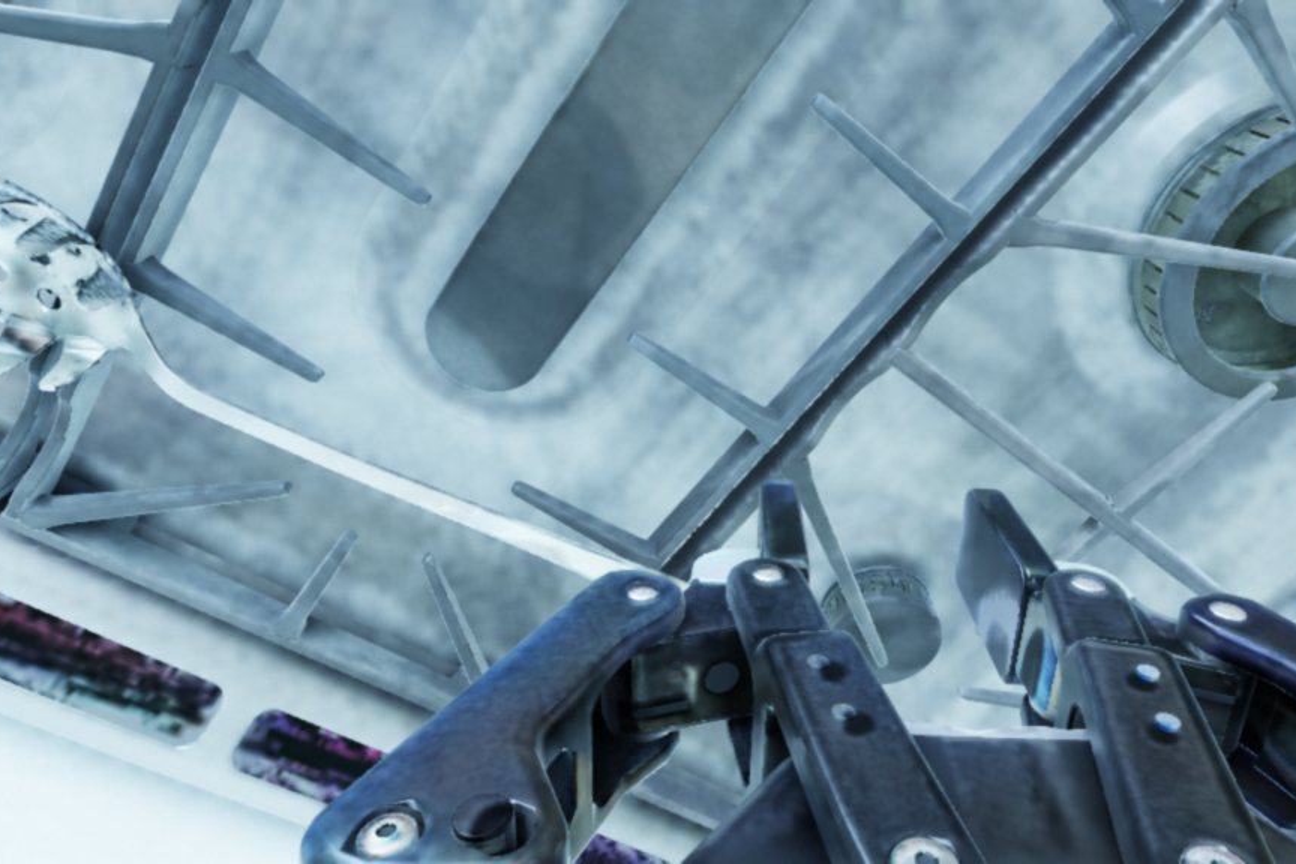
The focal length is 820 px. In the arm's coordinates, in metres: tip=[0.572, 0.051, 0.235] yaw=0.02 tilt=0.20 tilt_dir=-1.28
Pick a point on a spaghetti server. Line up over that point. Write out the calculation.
Spaghetti server: pixel (81, 330)
Where the gripper would land: (788, 236)
Gap right in the image ≈ -0.232 m
Gap up in the image ≈ -0.014 m
Image right, in the arm's axes = (cos(yaw), sin(yaw)) = (cos(0.02), sin(0.02)) = (1.000, 0.020)
Image up, in the arm's axes = (-sin(yaw), cos(yaw)) = (-0.020, 1.000)
Move = gap right * image right + gap up * image up = -0.232 * (1.000, 0.020) + (-0.014) * (-0.020, 1.000) = (-0.232, -0.019) m
Goal = tip + move = (0.572, 0.051) + (-0.232, -0.019) = (0.340, 0.032) m
Length of the move = sqrt((-0.232)^2 + (-0.019)^2) = 0.233 m
Lined up to begin with (within 0.02 m)? 0.233 >= 0.02, so no
